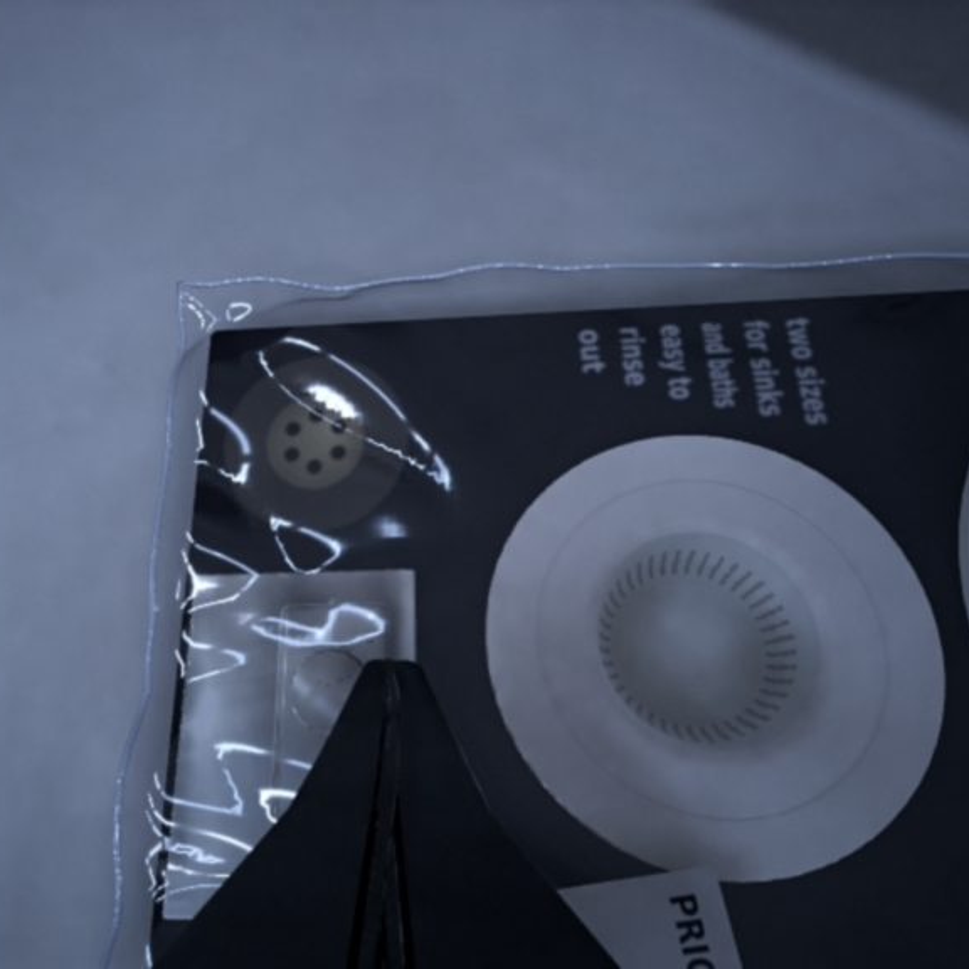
- How far away along the pointing direction is the spot at (875, 232) from the gripper fingertips in centimeters? A rough figure will do. Digits only.
= 10
- For alignment with the spot at (875, 232), what lateral step should the arm take in centimeters? A rough figure will do. Digits only. Use signs: + is left.
= -11
